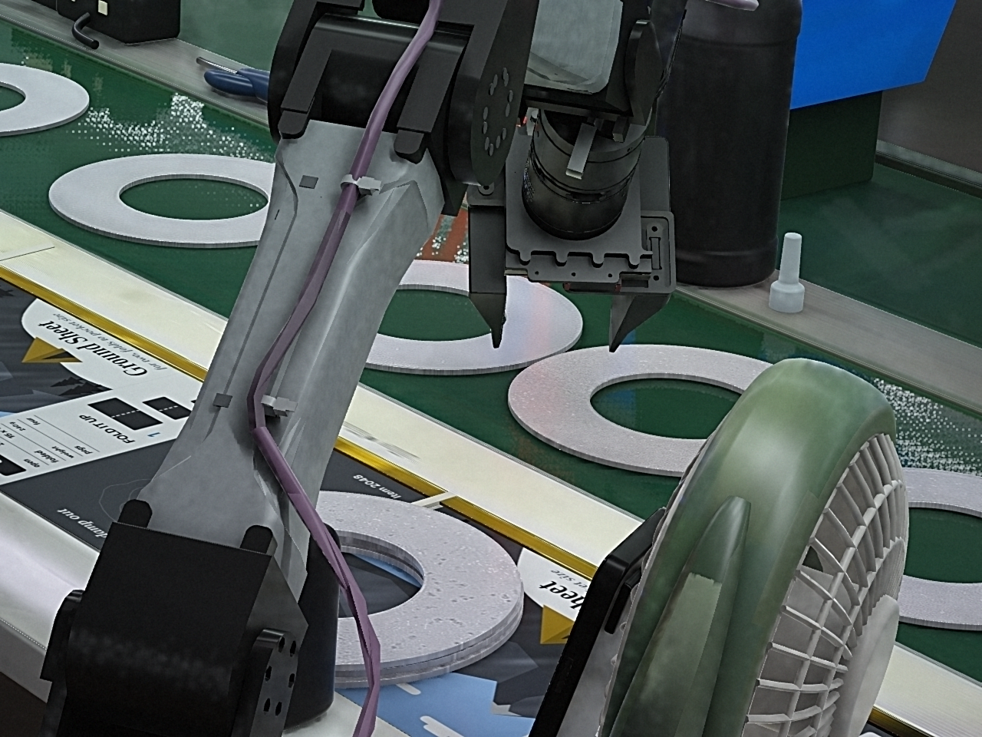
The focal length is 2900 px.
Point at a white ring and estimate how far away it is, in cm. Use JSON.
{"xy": [552, 396], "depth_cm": 170.8}
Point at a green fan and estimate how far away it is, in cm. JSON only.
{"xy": [820, 462], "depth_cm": 108.2}
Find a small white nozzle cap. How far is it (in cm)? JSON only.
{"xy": [780, 297], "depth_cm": 187.2}
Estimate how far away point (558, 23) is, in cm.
133.7
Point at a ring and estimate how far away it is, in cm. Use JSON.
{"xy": [472, 574], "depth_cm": 144.5}
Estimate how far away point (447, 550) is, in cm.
147.0
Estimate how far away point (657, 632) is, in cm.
105.4
